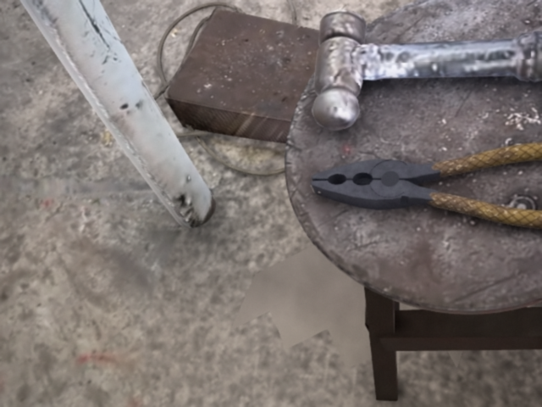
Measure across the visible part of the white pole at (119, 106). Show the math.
True span: about 4.8 cm
Endpoints: (101, 119), (148, 88)
Span in pixels = sqrt((148 - 101)^2 + (119 - 88)^2) = 56 px
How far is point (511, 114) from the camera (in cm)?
50.0
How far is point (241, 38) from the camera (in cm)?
90.5
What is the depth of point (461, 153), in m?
0.497
